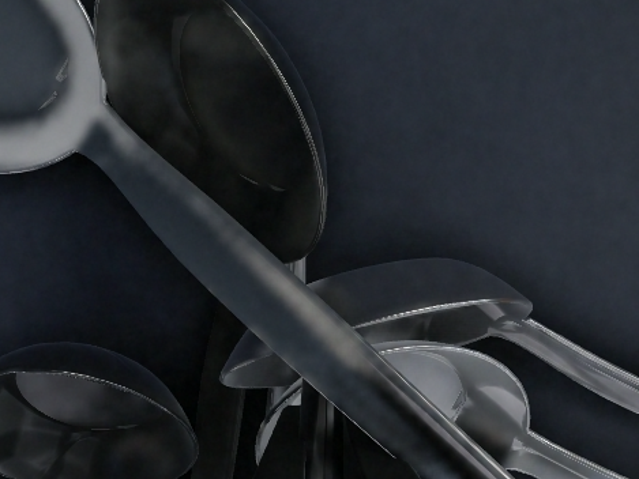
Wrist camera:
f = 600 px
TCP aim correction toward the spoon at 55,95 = left 4.9cm and up 5.2cm
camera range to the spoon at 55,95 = 11.1cm
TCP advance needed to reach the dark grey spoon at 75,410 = 1.6cm
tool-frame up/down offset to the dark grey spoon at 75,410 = down 1.2cm
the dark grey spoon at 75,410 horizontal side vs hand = left
